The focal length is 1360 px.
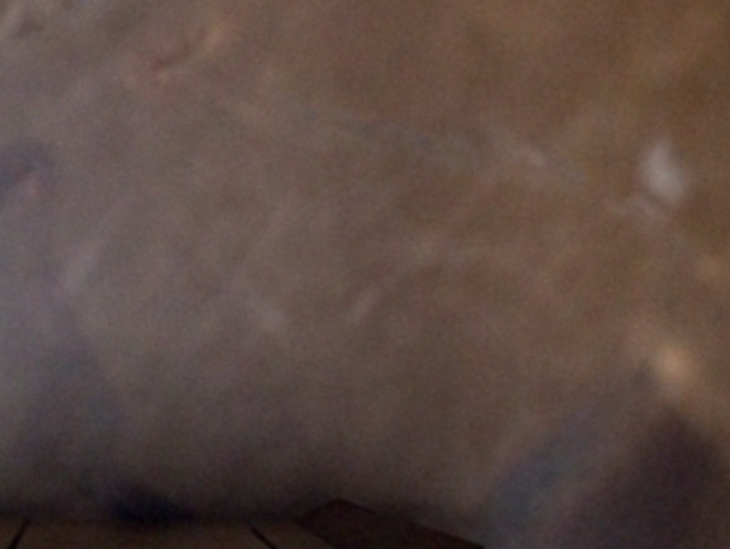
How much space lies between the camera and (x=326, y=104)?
15.9 cm

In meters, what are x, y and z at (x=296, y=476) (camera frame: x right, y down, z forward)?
(-0.008, 0.023, 0.159)

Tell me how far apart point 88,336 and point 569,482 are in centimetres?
5.8

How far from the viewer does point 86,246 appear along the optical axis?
0.155m

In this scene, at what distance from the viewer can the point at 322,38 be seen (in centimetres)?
15.8

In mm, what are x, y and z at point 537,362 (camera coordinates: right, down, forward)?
(20, 10, 162)

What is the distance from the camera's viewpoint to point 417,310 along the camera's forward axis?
160 millimetres

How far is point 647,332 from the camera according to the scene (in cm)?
16.4

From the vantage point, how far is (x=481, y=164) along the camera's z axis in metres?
0.161

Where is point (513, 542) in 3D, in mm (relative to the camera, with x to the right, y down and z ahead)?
(17, 31, 162)

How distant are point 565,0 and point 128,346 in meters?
0.065

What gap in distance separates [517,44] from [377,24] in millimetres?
17

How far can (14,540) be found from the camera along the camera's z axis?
0.474ft

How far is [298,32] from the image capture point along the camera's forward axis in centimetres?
15.8

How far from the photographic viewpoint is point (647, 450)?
16.4 centimetres
